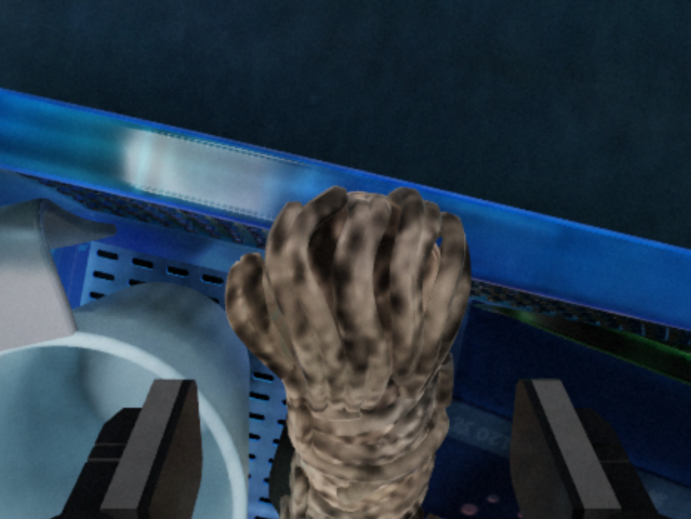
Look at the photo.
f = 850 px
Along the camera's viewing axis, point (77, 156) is 180 millimeters out.
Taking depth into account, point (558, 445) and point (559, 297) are 64 millimeters apart.
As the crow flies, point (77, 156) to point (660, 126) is 193 millimeters.
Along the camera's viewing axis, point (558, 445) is 128 millimeters out.
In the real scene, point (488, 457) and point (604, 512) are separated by 112 millimeters, point to point.
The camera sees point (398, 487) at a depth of 201 millimeters.
